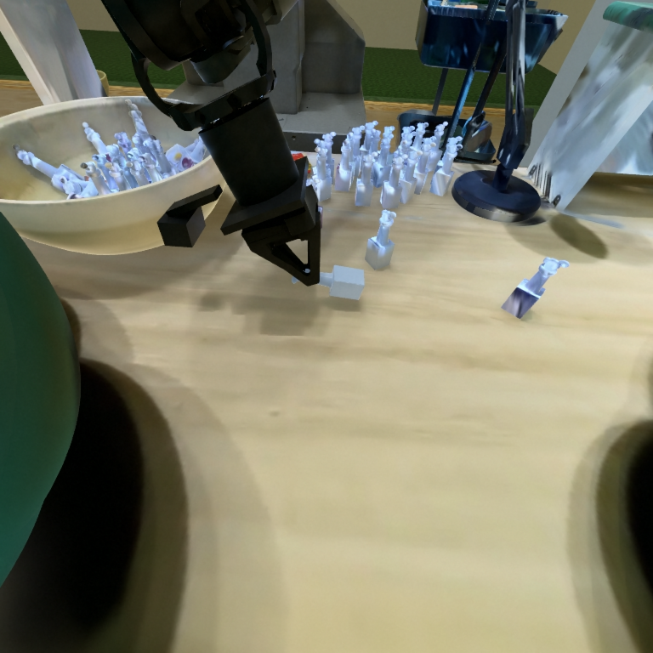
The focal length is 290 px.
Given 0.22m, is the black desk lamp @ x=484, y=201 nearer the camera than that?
No.
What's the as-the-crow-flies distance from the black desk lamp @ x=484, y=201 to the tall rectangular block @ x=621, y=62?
0.220m.
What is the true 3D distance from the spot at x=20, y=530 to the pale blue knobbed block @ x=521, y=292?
0.408m.
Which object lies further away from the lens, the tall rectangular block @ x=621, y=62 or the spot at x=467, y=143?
The spot at x=467, y=143.
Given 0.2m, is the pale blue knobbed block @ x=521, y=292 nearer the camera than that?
No.
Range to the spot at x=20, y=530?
0.123m.
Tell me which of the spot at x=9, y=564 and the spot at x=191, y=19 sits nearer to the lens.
The spot at x=9, y=564.
